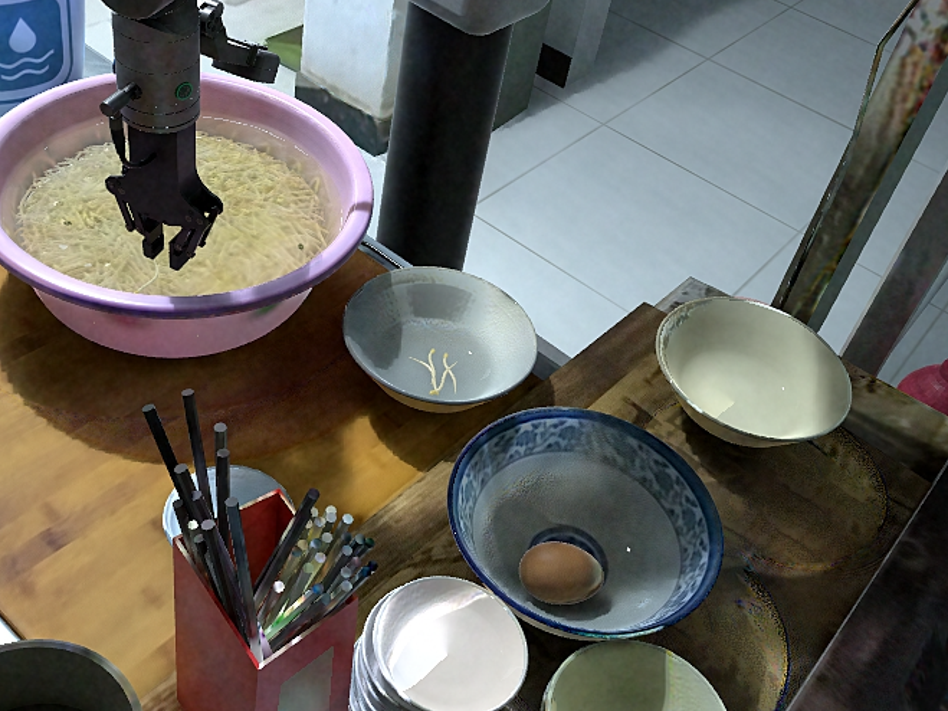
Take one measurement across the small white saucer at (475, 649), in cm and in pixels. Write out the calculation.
Actual size ≈ 9.7 cm
Edge pixels: (374, 647), (527, 647)
Size in pixels = 527 - 374 = 153 px
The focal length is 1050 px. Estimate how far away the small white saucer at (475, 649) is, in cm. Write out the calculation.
Depth = focal length · actual size / size in pixels = 1050 · 9.7 / 153 = 66.6 cm
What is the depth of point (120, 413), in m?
0.860
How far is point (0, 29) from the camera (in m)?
1.011
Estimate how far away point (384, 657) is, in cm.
62.7
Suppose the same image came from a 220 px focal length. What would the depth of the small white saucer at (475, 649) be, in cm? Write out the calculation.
Depth = focal length · actual size / size in pixels = 220 · 9.7 / 153 = 13.9 cm
